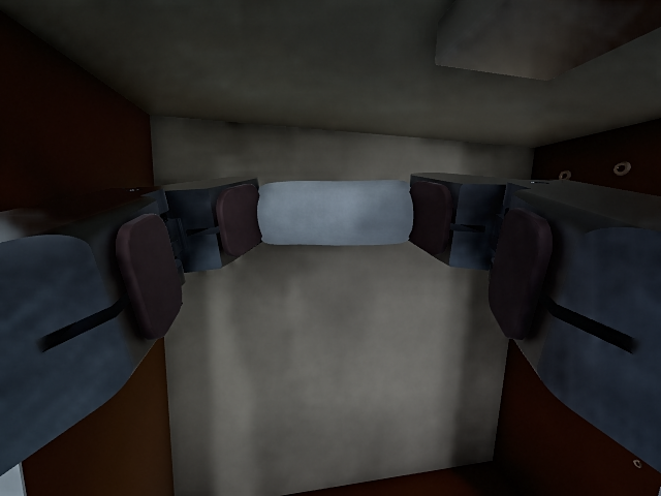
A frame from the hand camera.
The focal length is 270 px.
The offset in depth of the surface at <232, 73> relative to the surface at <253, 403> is -0.094 m.
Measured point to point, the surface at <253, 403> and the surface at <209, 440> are 0.043 m apart.
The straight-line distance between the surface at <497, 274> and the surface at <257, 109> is 0.142 m.
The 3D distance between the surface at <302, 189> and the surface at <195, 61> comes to 0.063 m.
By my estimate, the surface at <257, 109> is 0.148 m from the camera.
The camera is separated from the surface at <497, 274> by 0.072 m.
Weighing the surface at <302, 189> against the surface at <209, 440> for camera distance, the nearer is the surface at <302, 189>.
